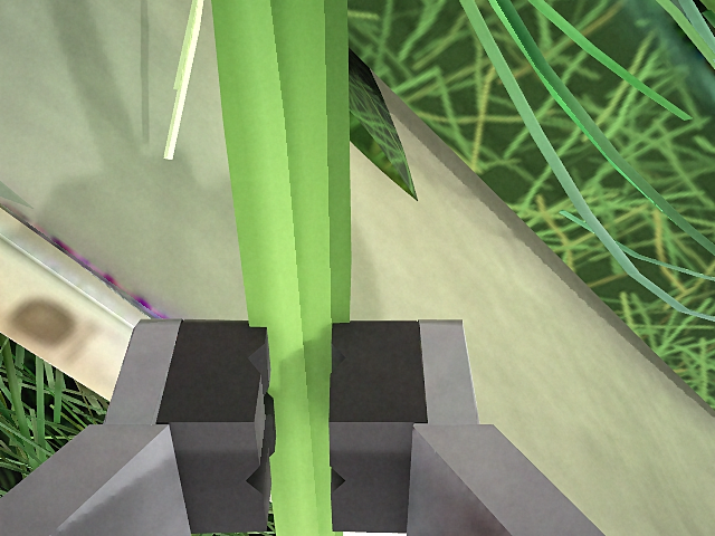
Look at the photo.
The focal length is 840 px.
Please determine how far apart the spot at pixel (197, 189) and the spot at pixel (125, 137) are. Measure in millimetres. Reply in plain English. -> The distance is about 22 millimeters.
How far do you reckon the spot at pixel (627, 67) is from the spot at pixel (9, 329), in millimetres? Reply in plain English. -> Close to 251 millimeters.
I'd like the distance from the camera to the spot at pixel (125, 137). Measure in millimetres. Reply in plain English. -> Roughly 204 millimeters from the viewpoint.
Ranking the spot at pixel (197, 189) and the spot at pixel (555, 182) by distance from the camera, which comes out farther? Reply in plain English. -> I'd go with the spot at pixel (555, 182).
